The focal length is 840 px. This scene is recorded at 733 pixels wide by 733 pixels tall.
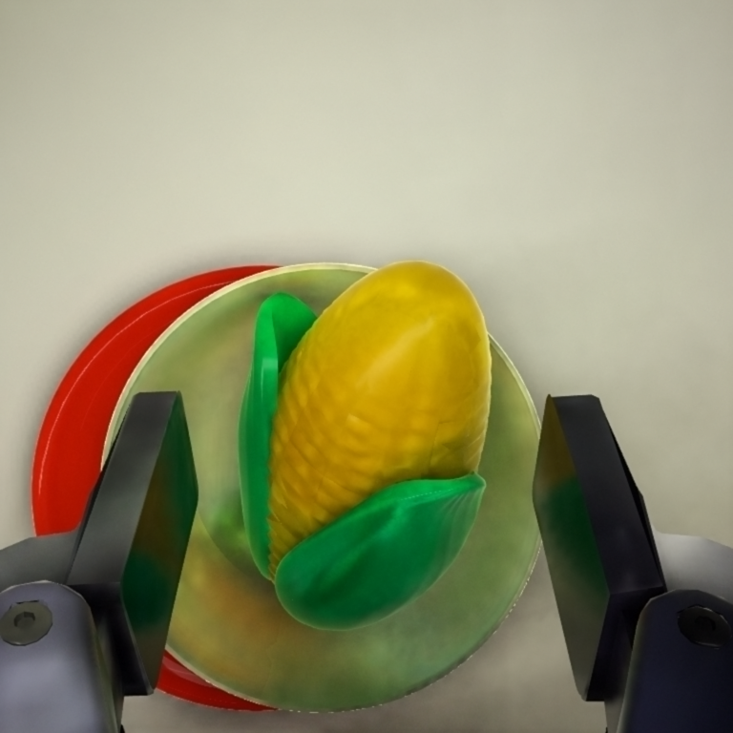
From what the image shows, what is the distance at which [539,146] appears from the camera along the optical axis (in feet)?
0.632

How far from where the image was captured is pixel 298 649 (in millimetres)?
168

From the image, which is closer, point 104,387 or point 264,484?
point 264,484

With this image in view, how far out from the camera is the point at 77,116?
18.0 cm

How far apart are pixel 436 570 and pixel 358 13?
0.122m

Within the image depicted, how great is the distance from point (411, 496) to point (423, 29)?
113 millimetres

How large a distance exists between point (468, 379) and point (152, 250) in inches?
3.39

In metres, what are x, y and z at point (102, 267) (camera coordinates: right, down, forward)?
(-0.058, -0.022, 0.182)

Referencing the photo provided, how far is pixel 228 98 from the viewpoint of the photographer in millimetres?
184

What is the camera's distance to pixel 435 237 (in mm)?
191

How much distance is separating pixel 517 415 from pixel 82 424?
88 millimetres

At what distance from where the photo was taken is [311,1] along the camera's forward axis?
185 millimetres

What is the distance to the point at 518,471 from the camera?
16.3 centimetres

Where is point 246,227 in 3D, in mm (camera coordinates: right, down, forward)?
(-27, -31, 185)

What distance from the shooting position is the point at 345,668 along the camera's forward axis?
164 millimetres

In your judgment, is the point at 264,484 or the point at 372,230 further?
the point at 372,230

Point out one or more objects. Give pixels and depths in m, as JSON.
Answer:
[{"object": "toy corn cob", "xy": [368, 474], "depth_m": 0.133}]

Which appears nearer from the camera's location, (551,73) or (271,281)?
(271,281)
